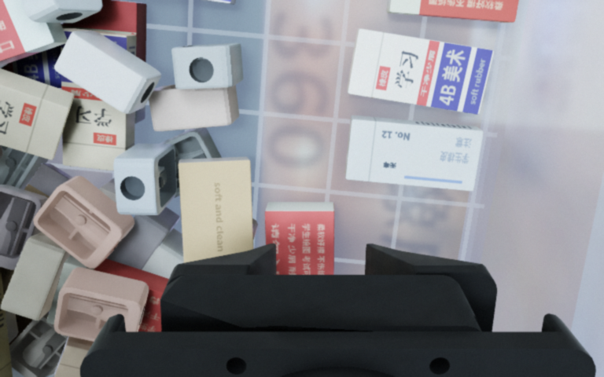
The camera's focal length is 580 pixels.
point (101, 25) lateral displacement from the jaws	left by 8 centimetres
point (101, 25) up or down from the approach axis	up
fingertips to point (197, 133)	7 centimetres
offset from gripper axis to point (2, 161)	left by 12 centimetres / up by 3 centimetres
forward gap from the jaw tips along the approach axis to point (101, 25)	2 centimetres
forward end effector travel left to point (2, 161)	2 centimetres
